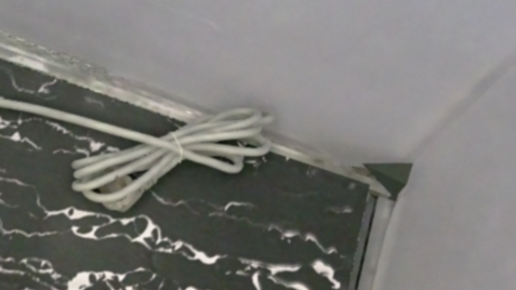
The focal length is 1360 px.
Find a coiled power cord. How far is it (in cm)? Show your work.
Location: (209, 127)
Edges: (82, 192), (260, 130)
Apparent size = sqrt((260 - 82)^2 + (192 - 130)^2) = 188 px
Physical size ≈ 17.1 cm
Depth = focal length * physical size / apparent size = 1360 * 17.1 / 188 = 123.7 cm
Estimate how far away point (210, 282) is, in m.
1.17
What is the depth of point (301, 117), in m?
1.22
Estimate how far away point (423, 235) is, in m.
1.13
